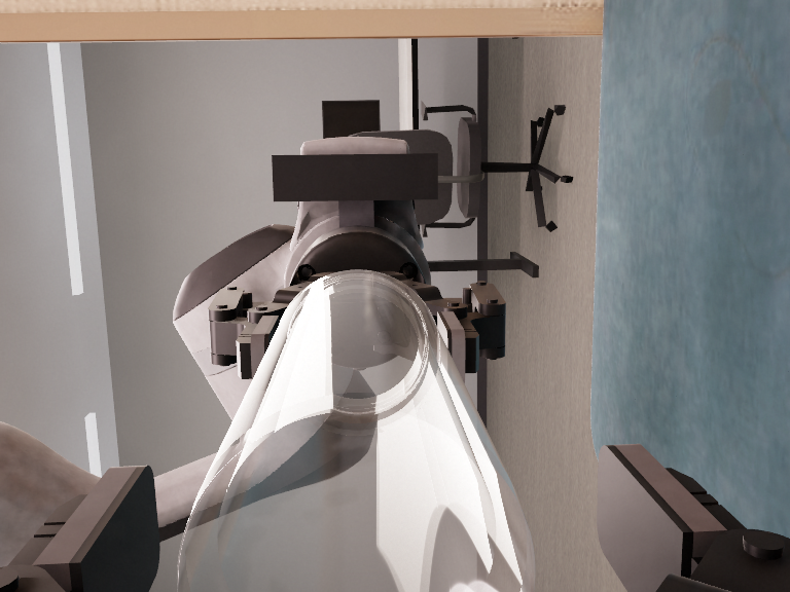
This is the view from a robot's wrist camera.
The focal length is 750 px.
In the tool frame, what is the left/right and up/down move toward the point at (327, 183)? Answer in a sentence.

The alignment correction needed for the point at (327, 183) in the gripper frame is 19 millimeters to the left and 52 millimeters up.

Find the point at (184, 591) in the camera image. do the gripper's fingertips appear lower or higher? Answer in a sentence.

In the camera image, the gripper's fingertips appear higher than the point at (184, 591).

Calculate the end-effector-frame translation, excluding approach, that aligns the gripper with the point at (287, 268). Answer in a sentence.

For the TCP to aim directly at the point at (287, 268), the required in-plane correction is 44 millimeters to the left and 2 millimeters up.

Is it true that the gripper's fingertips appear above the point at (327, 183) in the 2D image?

No.

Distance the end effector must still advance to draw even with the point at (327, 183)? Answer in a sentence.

The approach-axis offset between the TCP and the point at (327, 183) is 272 millimeters.

